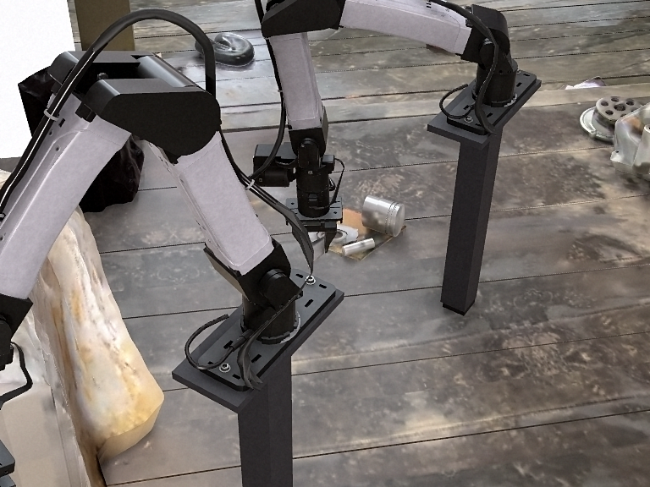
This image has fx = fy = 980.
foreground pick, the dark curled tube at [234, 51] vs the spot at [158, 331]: spot at [158, 331]
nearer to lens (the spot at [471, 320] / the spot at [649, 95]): spot at [471, 320]
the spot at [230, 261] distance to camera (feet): 3.4
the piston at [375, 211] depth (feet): 6.5
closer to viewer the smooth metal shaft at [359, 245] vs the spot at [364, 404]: spot at [364, 404]
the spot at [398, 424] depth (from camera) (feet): 5.4
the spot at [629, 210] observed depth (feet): 6.9
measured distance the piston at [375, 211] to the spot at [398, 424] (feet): 1.6
